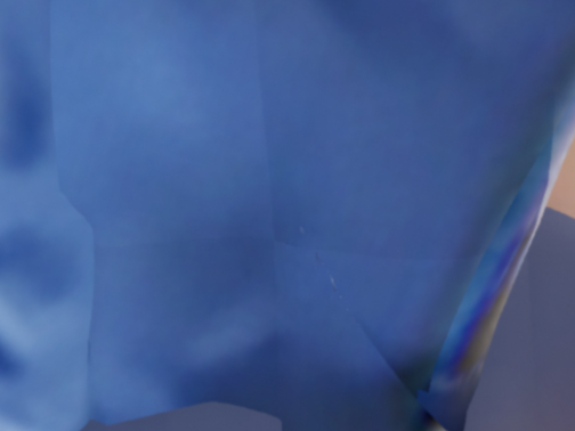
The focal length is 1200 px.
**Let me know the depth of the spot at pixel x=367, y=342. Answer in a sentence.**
It's about 14.9 centimeters away.

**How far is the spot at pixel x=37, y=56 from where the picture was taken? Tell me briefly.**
Estimated at 14.4 centimeters.

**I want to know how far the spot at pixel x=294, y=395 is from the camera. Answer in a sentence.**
Its depth is about 15.8 centimeters.

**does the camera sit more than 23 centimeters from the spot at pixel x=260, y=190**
no

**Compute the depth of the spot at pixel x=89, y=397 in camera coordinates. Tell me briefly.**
Around 16.7 centimeters.

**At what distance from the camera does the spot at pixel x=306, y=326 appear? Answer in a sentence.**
The camera is 15.4 centimeters from the spot at pixel x=306, y=326.

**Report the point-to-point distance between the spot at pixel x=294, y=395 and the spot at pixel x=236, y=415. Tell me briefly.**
Looks like 0.9 centimeters.

